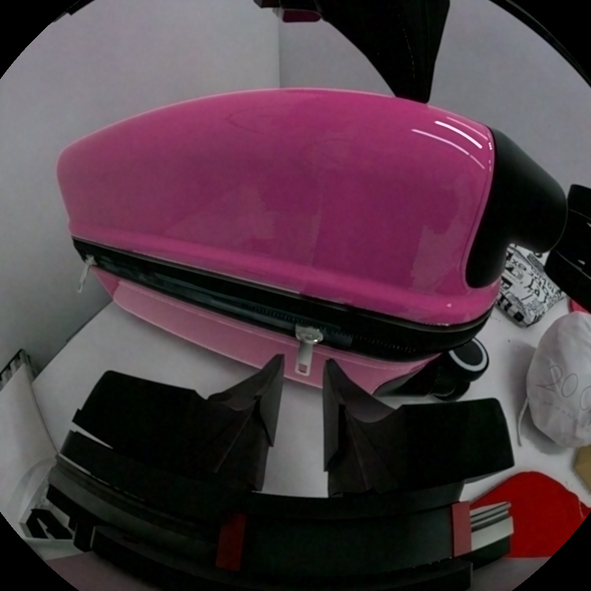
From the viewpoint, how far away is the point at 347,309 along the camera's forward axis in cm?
11.2

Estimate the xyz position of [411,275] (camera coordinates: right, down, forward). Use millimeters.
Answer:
(47, -8, 94)

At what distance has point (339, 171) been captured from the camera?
0.261 feet

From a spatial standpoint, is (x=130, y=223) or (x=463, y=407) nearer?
(x=463, y=407)

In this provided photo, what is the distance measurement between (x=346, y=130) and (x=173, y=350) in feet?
0.867

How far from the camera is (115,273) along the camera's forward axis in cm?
18.0

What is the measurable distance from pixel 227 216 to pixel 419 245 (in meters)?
0.083

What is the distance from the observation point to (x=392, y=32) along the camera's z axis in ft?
0.227

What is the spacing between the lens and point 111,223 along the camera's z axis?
0.143 m

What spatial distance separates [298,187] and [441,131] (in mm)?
57

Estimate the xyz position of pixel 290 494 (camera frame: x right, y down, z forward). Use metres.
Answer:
(-0.004, 0.161, 0.159)

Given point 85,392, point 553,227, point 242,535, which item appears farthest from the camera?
point 85,392

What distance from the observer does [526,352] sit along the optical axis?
23.6 cm

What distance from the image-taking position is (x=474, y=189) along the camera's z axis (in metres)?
0.066

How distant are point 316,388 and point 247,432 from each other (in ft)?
0.558

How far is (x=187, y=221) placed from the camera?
4.64 inches

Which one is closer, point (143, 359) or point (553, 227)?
point (553, 227)
